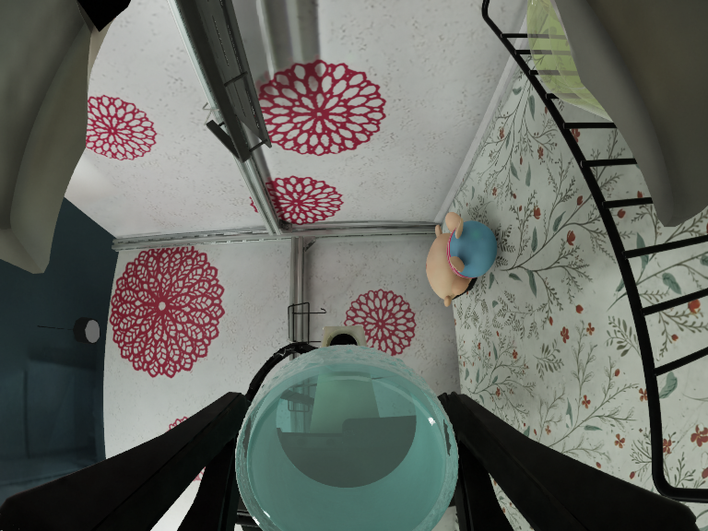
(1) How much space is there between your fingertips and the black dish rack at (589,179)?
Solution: 14.7 centimeters
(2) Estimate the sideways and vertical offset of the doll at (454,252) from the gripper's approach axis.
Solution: right by 15.5 centimeters / down by 7.4 centimeters
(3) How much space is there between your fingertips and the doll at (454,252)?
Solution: 42.5 centimeters
